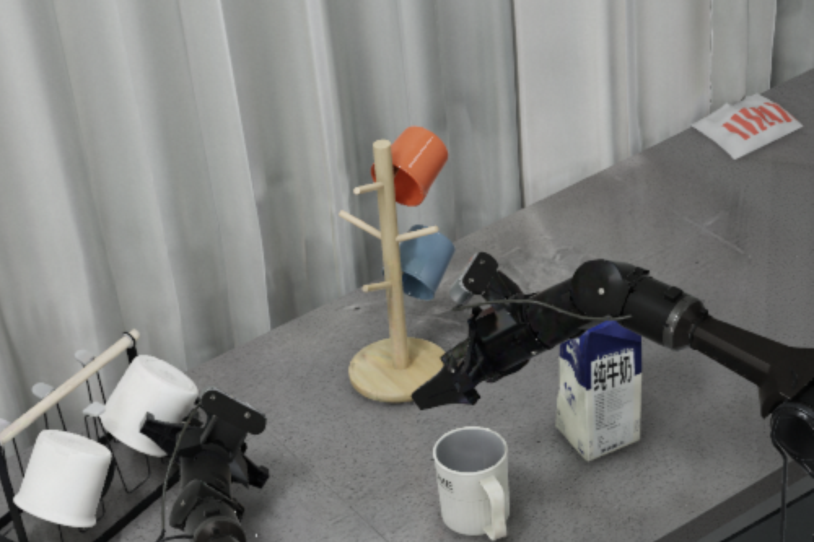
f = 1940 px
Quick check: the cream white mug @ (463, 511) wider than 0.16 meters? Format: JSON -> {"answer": false}
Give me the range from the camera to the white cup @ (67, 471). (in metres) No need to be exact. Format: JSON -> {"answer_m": 2.2}
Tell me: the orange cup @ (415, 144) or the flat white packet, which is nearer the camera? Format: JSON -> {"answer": "orange cup"}
